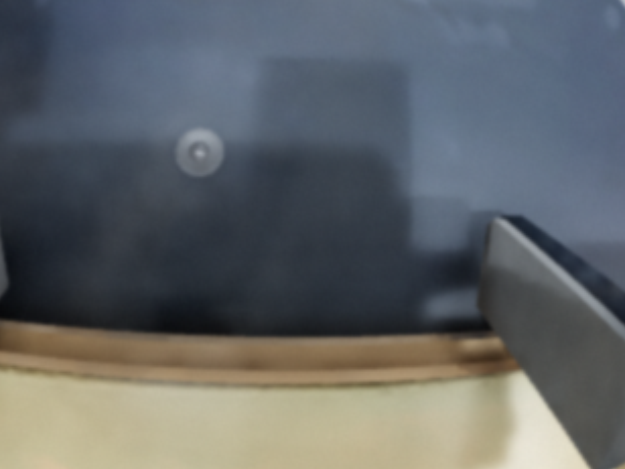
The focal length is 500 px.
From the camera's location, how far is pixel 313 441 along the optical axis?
70mm

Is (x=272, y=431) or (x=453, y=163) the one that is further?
(x=453, y=163)

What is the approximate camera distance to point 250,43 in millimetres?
88

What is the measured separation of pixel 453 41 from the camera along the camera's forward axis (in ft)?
0.31

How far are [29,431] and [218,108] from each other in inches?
2.49

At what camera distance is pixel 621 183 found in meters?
0.10

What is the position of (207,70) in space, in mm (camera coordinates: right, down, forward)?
(-19, -30, 87)

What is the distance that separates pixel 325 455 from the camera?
70 mm

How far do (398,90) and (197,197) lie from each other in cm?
4.2

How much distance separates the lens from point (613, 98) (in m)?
0.10

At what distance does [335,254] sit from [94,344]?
44 millimetres

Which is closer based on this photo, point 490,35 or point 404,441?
point 404,441

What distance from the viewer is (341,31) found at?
0.09 metres

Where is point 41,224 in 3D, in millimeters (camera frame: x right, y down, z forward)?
(-49, -1, 82)

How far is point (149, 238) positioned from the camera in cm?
8.5

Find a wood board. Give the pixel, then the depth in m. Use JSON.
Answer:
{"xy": [469, 348], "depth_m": 0.082}

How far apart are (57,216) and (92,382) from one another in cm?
3.3
